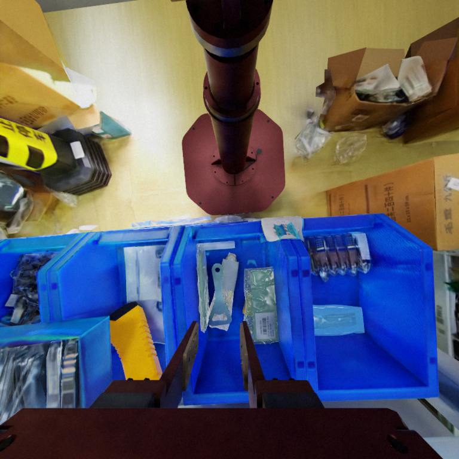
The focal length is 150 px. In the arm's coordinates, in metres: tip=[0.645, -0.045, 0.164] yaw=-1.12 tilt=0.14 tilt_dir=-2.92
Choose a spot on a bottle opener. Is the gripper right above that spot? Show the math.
Bottle opener: pixel (220, 303)
Going straight down, the gripper lands at: (224, 293)
Offset right in the image ≈ -0.005 m
Offset up in the image ≈ -0.014 m
Image right, in the arm's axes = (cos(yaw), sin(yaw)) = (cos(-1.12), sin(-1.12)) = (0.436, -0.900)
Image up, in the arm's axes = (-sin(yaw), cos(yaw)) = (0.900, 0.436)
Move = offset right × image right + offset up × image up = -0.005 × (0.436, -0.900) + (-0.014) × (0.900, 0.436) = (-0.015, -0.002) m
Target = tip + move = (0.645, -0.045) + (-0.015, -0.002) = (0.630, -0.047) m
Distance to move = √((-0.015)² + (-0.002)²) = 0.015 m
Lined up (within 0.02 m)? 0.015 < 0.02, so yes
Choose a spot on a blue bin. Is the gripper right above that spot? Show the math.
Blue bin: pixel (386, 339)
Going straight down, the gripper lands at: (224, 293)
Offset right in the image ≈ 0.193 m
Offset up in the image ≈ -0.038 m
Image right, in the arm's axes = (cos(yaw), sin(yaw)) = (cos(-1.12), sin(-1.12)) = (0.436, -0.900)
Image up, in the arm's axes = (-sin(yaw), cos(yaw)) = (0.900, 0.436)
Move = offset right × image right + offset up × image up = 0.193 × (0.436, -0.900) + (-0.038) × (0.900, 0.436) = (0.050, -0.190) m
Target = tip + move = (0.645, -0.045) + (0.050, -0.190) = (0.695, -0.235) m
Distance to move = √(0.050² + (-0.190)²) = 0.196 m
Lined up (within 0.02 m)? 0.196 ≥ 0.02, so no
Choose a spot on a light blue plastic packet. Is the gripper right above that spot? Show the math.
Light blue plastic packet: pixel (347, 321)
Going straight down, the gripper lands at: (224, 293)
Offset right in the image ≈ 0.166 m
Offset up in the image ≈ -0.034 m
Image right, in the arm's axes = (cos(yaw), sin(yaw)) = (cos(-1.12), sin(-1.12)) = (0.436, -0.900)
Image up, in the arm's axes = (-sin(yaw), cos(yaw)) = (0.900, 0.436)
Move = offset right × image right + offset up × image up = 0.166 × (0.436, -0.900) + (-0.034) × (0.900, 0.436) = (0.042, -0.164) m
Target = tip + move = (0.645, -0.045) + (0.042, -0.164) = (0.687, -0.209) m
Distance to move = √(0.042² + (-0.164)²) = 0.169 m
Lined up (within 0.02 m)? 0.169 ≥ 0.02, so no
